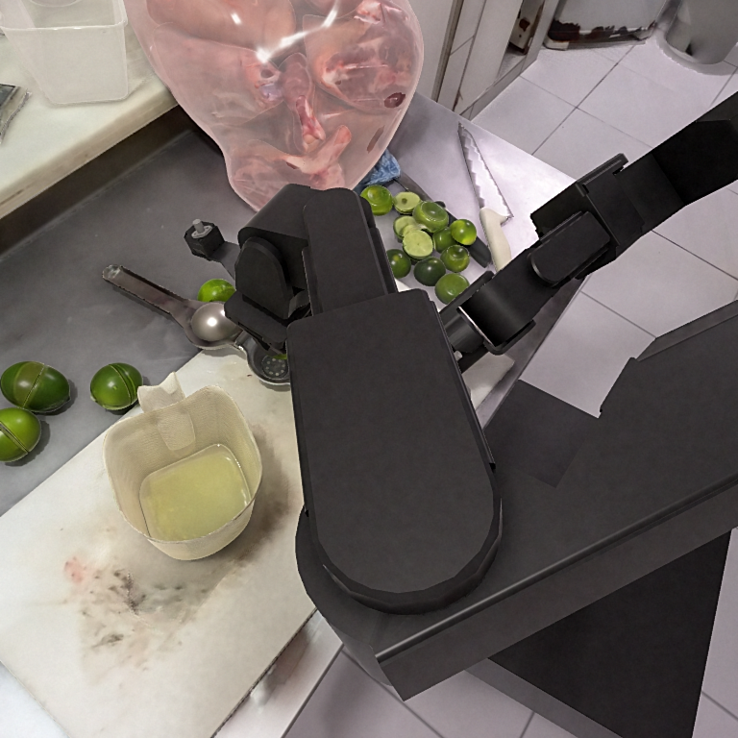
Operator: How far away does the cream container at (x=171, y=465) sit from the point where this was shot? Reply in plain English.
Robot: 60.7 centimeters.
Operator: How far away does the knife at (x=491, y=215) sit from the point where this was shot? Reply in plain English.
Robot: 86.2 centimeters.
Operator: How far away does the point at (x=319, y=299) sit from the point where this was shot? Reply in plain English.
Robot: 37.2 centimeters.
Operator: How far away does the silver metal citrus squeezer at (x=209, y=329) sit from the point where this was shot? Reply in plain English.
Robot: 66.5 centimeters.
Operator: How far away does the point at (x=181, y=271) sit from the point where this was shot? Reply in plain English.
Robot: 76.7 centimeters.
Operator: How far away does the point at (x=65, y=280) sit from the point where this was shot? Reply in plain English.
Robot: 74.0 centimeters.
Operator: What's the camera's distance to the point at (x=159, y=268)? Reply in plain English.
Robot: It's roughly 76.6 centimeters from the lens.
